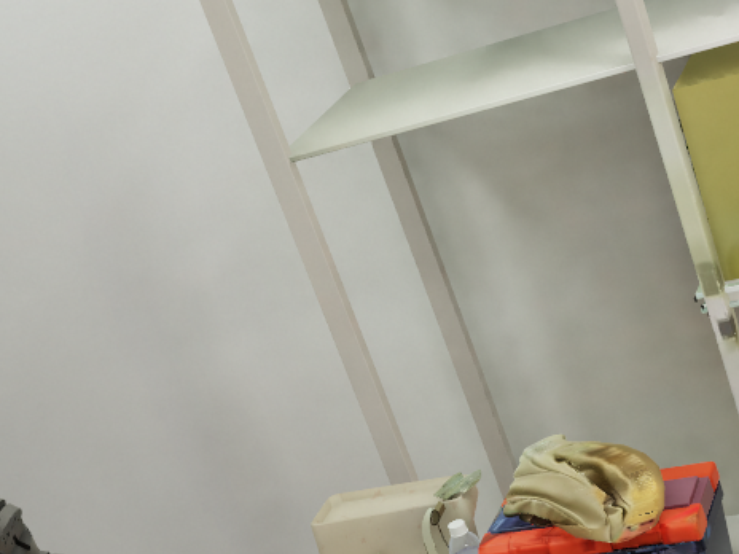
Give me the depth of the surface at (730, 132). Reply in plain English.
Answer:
From the look of it, the surface at (730, 132) is 303 cm from the camera.
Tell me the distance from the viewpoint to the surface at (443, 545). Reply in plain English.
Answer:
In camera coordinates, the surface at (443, 545) has a depth of 315 cm.
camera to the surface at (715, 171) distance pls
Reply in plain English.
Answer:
Looking through the camera, the surface at (715, 171) is about 306 cm away.
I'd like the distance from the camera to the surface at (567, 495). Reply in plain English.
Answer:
Measured from the camera, the surface at (567, 495) is 296 cm away.
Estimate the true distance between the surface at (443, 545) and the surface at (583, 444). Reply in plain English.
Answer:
The actual distance between the surface at (443, 545) and the surface at (583, 444) is close to 34 cm.
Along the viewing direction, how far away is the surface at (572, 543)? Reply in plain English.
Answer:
In camera coordinates, the surface at (572, 543) has a depth of 298 cm.
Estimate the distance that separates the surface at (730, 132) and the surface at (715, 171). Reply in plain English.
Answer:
distance from the surface at (730, 132) to the surface at (715, 171) is roughly 7 cm
